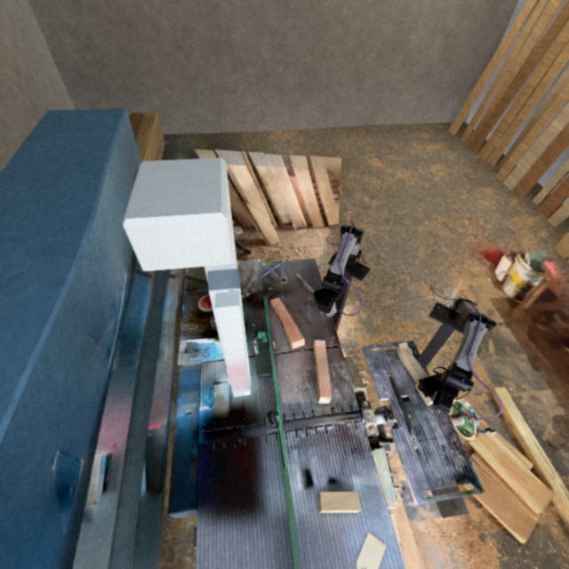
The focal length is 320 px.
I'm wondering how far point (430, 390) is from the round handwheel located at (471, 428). about 1.5 feet
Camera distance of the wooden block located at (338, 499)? about 3.4 feet
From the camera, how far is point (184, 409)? about 4.2 feet
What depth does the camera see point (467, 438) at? about 4.9 feet
